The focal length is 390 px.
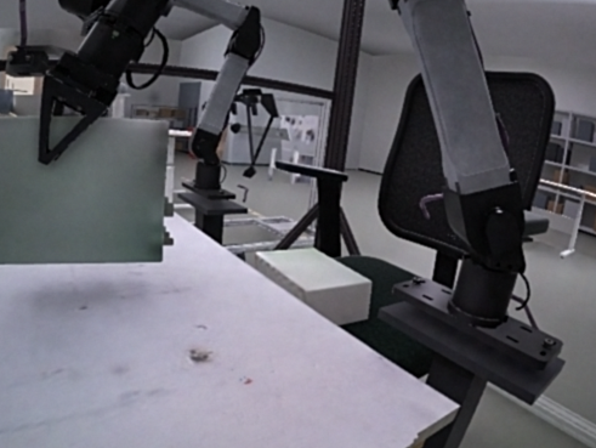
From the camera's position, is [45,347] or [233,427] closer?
[233,427]

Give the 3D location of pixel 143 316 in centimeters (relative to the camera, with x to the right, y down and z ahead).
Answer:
(-16.0, 9.3, 36.9)

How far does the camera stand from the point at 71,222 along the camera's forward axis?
0.34 metres

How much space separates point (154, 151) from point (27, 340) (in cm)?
22.2

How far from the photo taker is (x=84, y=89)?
29.4 centimetres

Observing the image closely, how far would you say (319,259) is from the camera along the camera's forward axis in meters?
0.78

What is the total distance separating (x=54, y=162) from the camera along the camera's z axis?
0.32 meters

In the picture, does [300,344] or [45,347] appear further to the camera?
[300,344]

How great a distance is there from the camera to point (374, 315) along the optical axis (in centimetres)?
72.0

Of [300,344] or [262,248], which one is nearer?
[300,344]

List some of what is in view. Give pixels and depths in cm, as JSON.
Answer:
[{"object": "large rectangular box", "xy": [80, 217], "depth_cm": 34.3}]

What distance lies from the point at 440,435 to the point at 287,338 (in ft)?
0.75

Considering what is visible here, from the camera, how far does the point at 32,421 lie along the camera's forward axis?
200mm

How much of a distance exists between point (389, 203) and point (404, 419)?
2.894 feet

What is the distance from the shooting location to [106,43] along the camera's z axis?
32.0cm

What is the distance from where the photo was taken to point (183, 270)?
0.51 m

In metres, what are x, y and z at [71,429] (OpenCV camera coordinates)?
(-0.156, 0.135, 0.204)

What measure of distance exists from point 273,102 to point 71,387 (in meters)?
2.05
